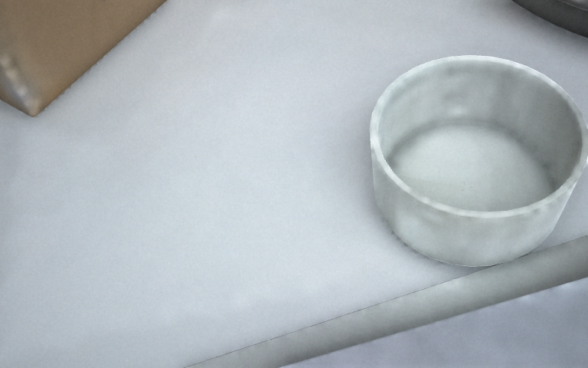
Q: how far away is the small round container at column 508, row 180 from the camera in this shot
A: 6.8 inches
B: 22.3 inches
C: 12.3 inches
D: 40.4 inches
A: C
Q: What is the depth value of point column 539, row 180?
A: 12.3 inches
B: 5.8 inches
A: A
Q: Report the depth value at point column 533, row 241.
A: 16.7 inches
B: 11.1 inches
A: B
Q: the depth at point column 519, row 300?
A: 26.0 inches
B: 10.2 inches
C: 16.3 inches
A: B
